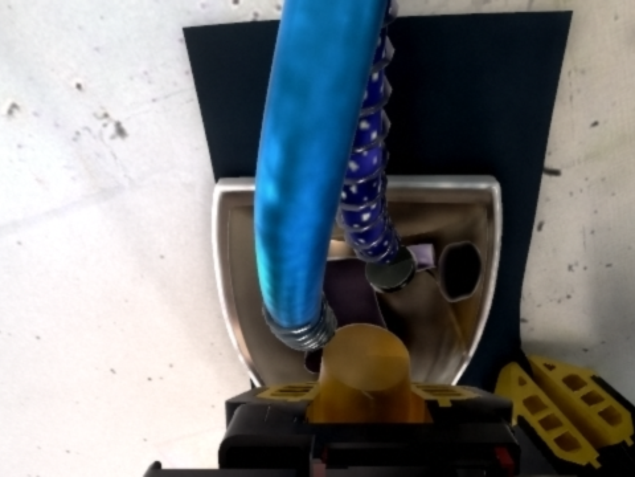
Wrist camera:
Quick one: depth of the clothes iron at (x=311, y=253) (cm)? Answer in JSON.
=> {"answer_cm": 7.0}
Quick one: depth of the spot at pixel (x=504, y=251) (cm)? Answer in JSON.
=> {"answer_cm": 24.2}
Quick one: depth of the spot at pixel (x=136, y=318) (cm)? Answer in JSON.
=> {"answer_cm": 27.7}
Quick one: depth of the spot at pixel (x=160, y=420) (cm)? Answer in JSON.
=> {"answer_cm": 32.1}
Quick one: depth of the spot at pixel (x=158, y=208) (cm)? Answer in JSON.
=> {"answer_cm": 24.0}
